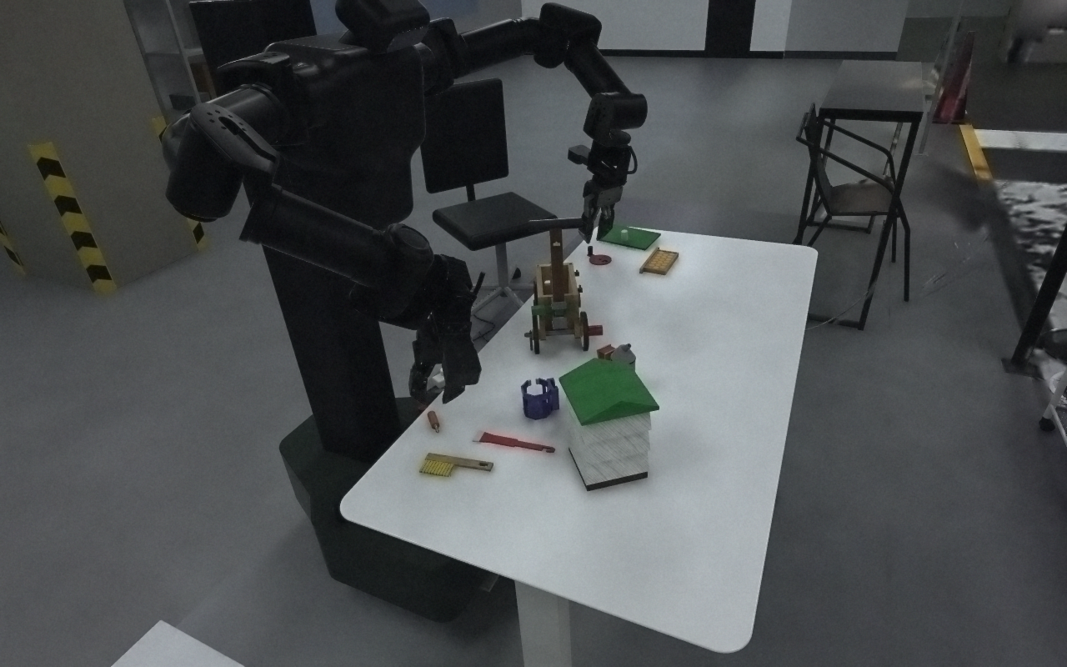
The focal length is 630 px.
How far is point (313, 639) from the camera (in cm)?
161.3
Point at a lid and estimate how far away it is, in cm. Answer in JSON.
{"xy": [649, 238], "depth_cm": 169.5}
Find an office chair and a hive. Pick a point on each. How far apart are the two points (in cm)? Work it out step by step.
Office chair: at (458, 127), depth ≈ 277.5 cm
Hive: at (595, 420), depth ≈ 85.8 cm
Gap across the image ≈ 110.9 cm
Depth gap = 277.5 − 85.8 = 191.7 cm
Total distance = √(gap across the image² + depth gap²) = √(110.9² + 191.7²) = 221.5 cm
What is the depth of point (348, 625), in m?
1.641
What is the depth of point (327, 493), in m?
1.617
